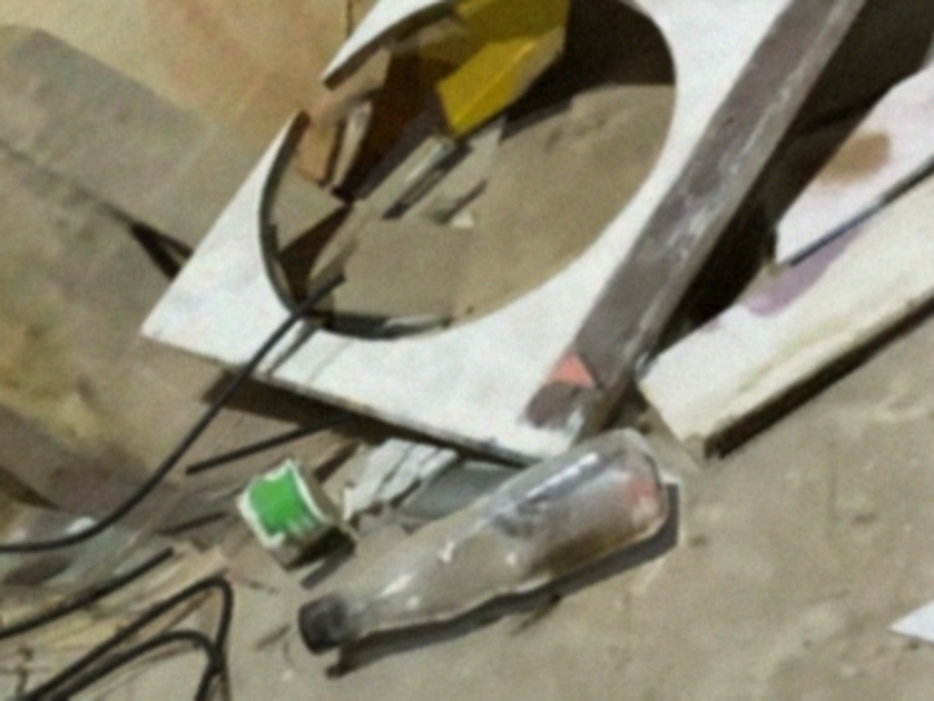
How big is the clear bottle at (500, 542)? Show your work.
Physical span ≈ 22.7 cm
Endpoints: (301, 635), (659, 468)
Span in pixels = √((659 − 301)² + (635 − 468)²) = 395 px
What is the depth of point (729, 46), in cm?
125.7
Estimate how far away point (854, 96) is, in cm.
130.7
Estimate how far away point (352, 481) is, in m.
1.208
